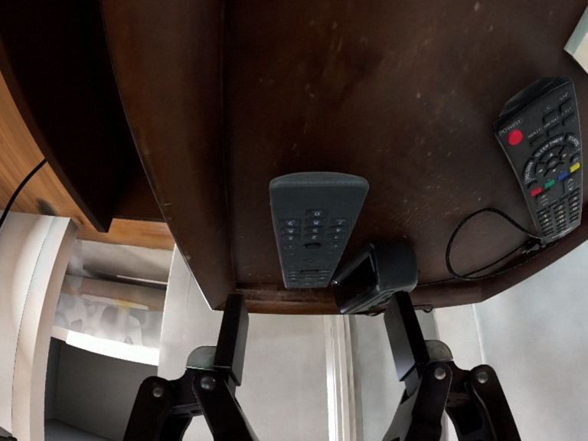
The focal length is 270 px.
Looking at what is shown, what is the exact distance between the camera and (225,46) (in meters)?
0.083

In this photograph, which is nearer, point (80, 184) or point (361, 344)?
point (80, 184)

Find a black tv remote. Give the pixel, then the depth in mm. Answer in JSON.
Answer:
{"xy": [549, 156], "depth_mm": 90}

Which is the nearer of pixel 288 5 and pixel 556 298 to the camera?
pixel 288 5

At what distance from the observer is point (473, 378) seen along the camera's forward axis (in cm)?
7.2

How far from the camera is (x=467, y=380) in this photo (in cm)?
7.3

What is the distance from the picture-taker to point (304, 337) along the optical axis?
4.212 ft

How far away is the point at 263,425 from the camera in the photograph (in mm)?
1004

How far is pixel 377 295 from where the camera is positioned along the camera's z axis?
0.205 m

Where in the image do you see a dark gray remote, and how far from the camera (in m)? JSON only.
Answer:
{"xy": [302, 217], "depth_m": 0.136}

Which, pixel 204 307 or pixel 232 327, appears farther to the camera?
pixel 204 307

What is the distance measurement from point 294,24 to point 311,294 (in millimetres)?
277

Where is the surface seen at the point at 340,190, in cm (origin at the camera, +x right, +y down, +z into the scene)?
(2.0, -1.3, 11.5)

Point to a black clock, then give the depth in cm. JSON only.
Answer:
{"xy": [357, 279], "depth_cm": 22.9}

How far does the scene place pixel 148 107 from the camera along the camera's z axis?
3.00 inches

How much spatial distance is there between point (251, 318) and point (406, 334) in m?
1.302

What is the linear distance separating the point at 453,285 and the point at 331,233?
29.7 cm

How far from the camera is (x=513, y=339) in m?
0.305

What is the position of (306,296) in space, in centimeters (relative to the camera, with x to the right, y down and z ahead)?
(1.5, 8.9, 30.5)

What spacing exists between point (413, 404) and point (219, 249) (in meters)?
0.156
